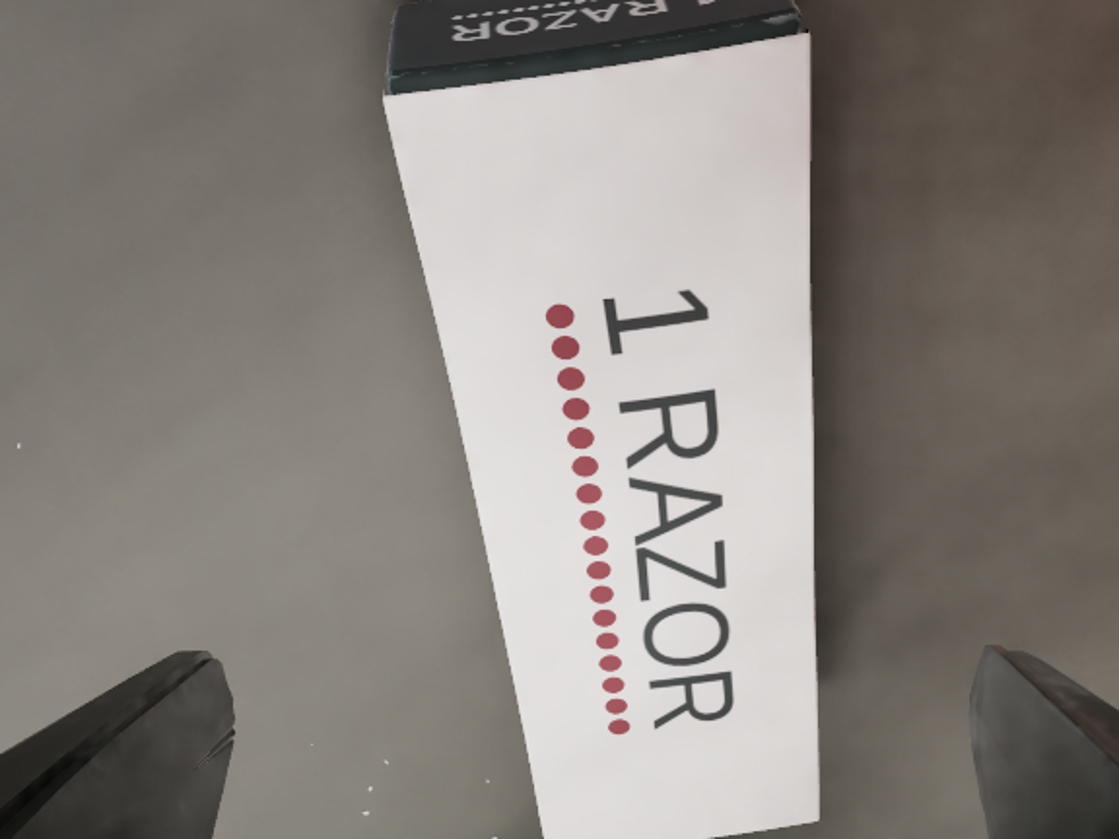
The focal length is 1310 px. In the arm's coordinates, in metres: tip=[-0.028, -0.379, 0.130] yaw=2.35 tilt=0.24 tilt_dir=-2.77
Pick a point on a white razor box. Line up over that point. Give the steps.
White razor box: at (624, 253)
Spot straight below the gripper: (544, 331)
Error right in the image ~ 0.012 m
Error up in the image ~ 0.012 m
Image right, in the arm's axes = (cos(yaw), sin(yaw)) = (cos(2.35), sin(2.35)) = (-0.703, 0.711)
Image up, in the arm's axes = (-sin(yaw), cos(yaw)) = (-0.711, -0.703)
Move = error right * image right + error up * image up = 0.012 * (-0.703, 0.711) + 0.012 * (-0.711, -0.703) = (-0.017, 0.000) m
New position = tip + move = (-0.028, -0.379) + (-0.017, 0.000) = (-0.045, -0.379) m
Length of the move = sqrt((-0.017)**2 + 0.000**2) = 0.017 m
Lined up to begin with (within 0.02 m)? 0.017 < 0.02, so yes
